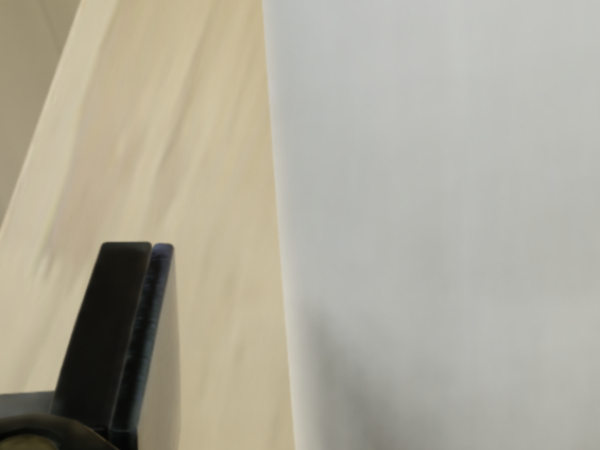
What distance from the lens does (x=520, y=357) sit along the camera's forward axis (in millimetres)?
145

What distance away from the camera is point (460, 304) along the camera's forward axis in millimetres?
146

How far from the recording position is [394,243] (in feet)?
0.49

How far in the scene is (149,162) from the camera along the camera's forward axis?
284 millimetres

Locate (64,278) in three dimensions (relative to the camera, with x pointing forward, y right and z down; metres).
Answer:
(0.287, -0.043, 0.010)

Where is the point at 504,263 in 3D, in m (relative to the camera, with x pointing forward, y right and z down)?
(0.142, 0.018, 0.003)

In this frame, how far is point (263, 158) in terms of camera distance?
27.2cm

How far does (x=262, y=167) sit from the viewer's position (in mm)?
272

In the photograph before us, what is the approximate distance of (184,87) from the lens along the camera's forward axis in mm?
284

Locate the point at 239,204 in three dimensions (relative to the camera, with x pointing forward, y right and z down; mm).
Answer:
(272, -10, -4)

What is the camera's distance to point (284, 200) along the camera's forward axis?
0.17 m

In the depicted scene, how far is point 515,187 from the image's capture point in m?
0.14
